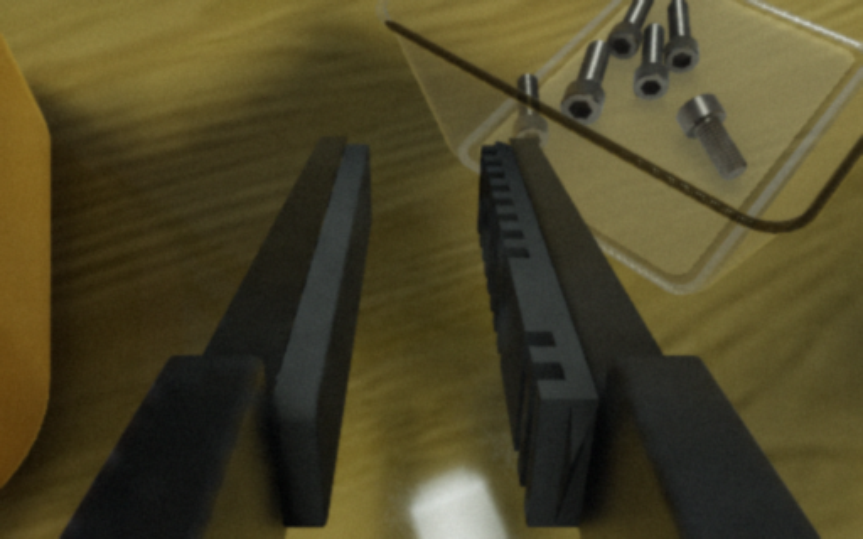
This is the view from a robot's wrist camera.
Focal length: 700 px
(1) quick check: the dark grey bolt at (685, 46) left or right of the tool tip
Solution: Right
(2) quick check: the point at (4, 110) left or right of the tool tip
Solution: Left
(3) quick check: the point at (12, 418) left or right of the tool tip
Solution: Left
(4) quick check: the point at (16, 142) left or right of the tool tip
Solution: Left
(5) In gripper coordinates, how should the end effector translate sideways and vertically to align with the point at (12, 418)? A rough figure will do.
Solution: 9 centimetres left; 7 centimetres down
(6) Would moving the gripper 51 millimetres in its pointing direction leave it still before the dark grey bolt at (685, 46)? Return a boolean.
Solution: True
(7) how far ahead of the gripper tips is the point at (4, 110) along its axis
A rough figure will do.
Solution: 8 centimetres
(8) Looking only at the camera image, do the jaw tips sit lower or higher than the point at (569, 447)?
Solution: Higher
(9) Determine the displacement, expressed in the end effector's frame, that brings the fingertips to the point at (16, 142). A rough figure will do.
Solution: 10 centimetres left; 2 centimetres down; 8 centimetres forward
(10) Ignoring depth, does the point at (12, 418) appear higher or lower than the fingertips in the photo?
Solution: Lower
